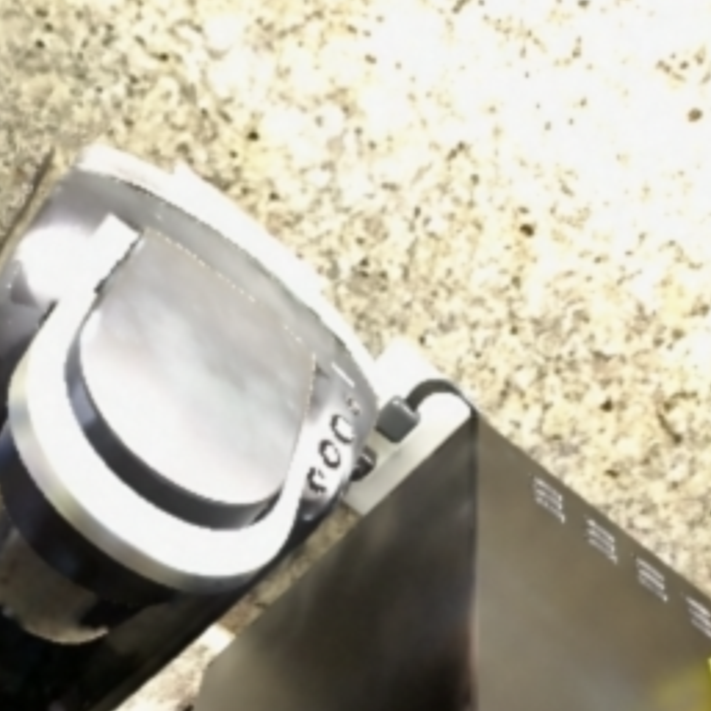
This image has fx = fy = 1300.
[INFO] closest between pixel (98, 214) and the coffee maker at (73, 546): coffee maker at (73, 546)
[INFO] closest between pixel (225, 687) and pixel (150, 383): pixel (150, 383)
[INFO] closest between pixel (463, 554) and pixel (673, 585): pixel (463, 554)
